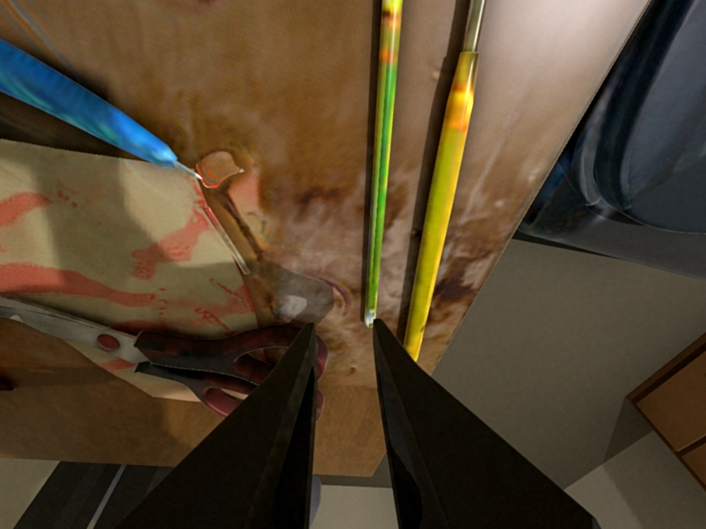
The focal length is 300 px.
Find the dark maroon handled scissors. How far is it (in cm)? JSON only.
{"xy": [156, 355], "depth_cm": 13.7}
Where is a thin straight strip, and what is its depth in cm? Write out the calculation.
Pixel: (216, 222)
Edge pixels: (205, 207), (248, 273)
Span in pixels = sqrt((248 - 205)^2 + (273 - 207)^2) = 79 px
Real span ≈ 3.2 cm
Distance = focal length * real span / span in pixels = 300 * 3.2 / 79 = 12.2 cm
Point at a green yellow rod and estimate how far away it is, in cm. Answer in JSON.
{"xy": [389, 14], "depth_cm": 7.7}
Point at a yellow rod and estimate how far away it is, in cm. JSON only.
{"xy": [441, 196], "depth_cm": 10.3}
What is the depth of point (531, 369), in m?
1.40
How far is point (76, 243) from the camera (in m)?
0.12
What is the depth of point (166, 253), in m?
0.12
